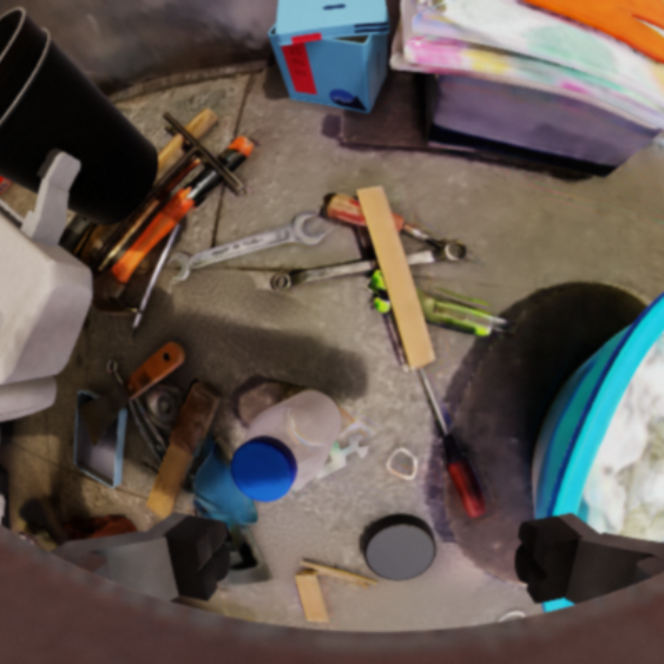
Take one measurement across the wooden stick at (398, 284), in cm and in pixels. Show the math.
Real span ≈ 19.4 cm
Edges: (370, 188), (423, 366)
Span in the image = sqrt((423 - 370)^2 + (366 - 188)^2) = 186 px
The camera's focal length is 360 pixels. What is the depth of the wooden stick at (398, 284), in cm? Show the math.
Distance = focal length * real span / span in the image = 360 * 19.4 / 186 = 37.5 cm
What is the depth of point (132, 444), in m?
0.39
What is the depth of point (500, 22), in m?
0.17
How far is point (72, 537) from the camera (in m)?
0.37
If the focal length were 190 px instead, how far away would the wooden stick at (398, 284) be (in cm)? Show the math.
Distance = focal length * real span / span in the image = 190 * 19.4 / 186 = 19.8 cm
